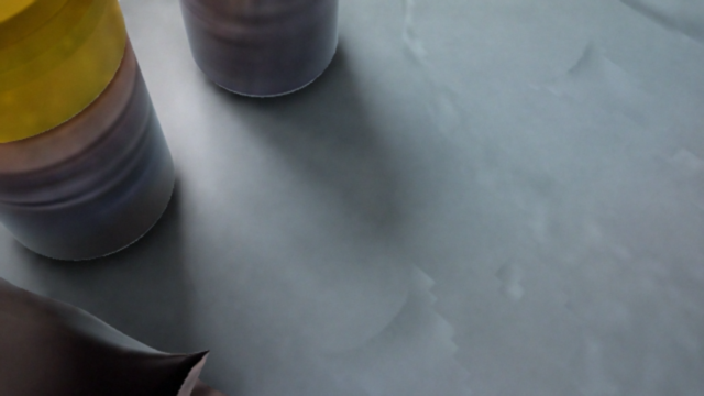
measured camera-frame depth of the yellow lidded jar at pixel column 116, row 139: 181 millimeters
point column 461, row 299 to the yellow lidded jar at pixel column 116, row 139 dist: 122 millimeters
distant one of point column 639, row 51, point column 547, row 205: point column 639, row 51
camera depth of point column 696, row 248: 238 millimeters
